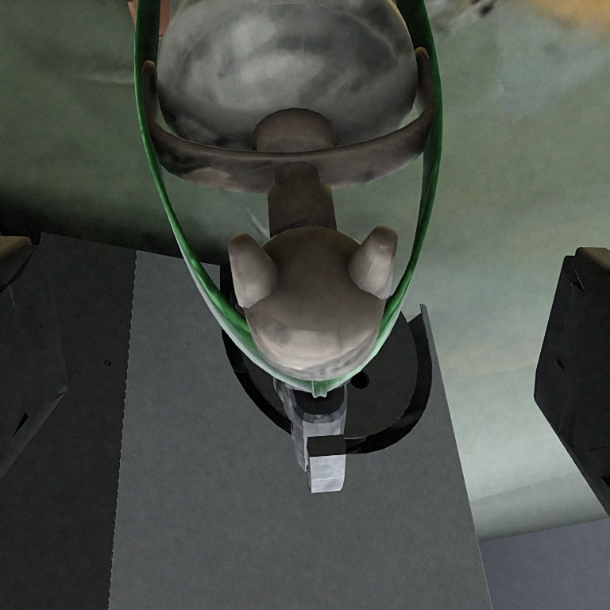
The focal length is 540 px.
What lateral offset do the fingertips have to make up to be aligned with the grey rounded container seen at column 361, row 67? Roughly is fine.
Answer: Right 2 cm
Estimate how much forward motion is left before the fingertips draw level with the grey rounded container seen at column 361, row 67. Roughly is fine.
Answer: 13 cm
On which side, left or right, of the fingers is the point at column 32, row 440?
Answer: Left
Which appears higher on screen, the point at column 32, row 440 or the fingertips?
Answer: The fingertips
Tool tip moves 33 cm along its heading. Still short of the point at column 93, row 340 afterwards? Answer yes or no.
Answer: No
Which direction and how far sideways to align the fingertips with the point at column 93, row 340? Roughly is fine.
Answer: Left 15 cm
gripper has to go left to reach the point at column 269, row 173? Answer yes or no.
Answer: Yes
